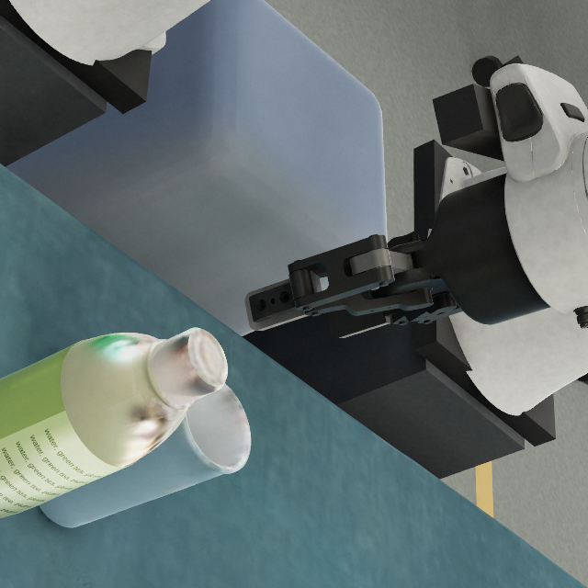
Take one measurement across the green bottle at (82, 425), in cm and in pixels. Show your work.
Physical size ≈ 6.0 cm
Opposite edges: (51, 355), (104, 475)
Size in the image = sqrt((104 - 51)^2 + (475 - 355)^2) = 131 px
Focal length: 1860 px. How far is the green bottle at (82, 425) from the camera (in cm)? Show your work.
Distance from the camera = focal length * physical size / size in the image = 1860 * 6.0 / 131 = 85.2 cm
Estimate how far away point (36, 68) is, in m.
1.167
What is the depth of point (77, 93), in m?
1.184
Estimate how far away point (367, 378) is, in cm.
145.7
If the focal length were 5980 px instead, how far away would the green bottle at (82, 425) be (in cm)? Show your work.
Distance from the camera = focal length * physical size / size in the image = 5980 * 6.0 / 131 = 273.9 cm
